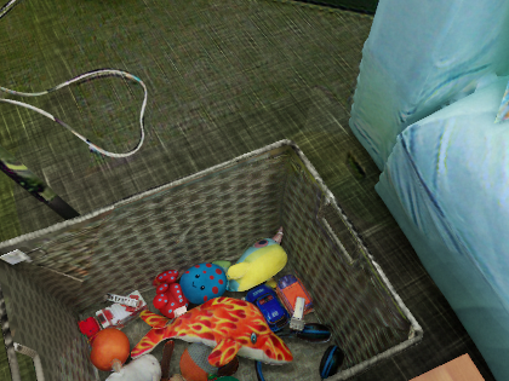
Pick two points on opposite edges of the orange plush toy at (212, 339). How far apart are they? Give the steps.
Real size ≈ 12.2 cm
Edges: (212, 298), (212, 365)
Size in pixels = 365 − 298 = 67 px
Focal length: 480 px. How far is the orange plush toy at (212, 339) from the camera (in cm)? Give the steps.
Depth = focal length × real size ÷ size in pixels = 480 × 12.2 ÷ 67 = 87.4 cm
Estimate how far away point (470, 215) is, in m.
0.672
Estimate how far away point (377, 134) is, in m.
1.043
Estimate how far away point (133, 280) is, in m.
0.951
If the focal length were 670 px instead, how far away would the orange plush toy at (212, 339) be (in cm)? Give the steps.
Depth = focal length × real size ÷ size in pixels = 670 × 12.2 ÷ 67 = 122.0 cm
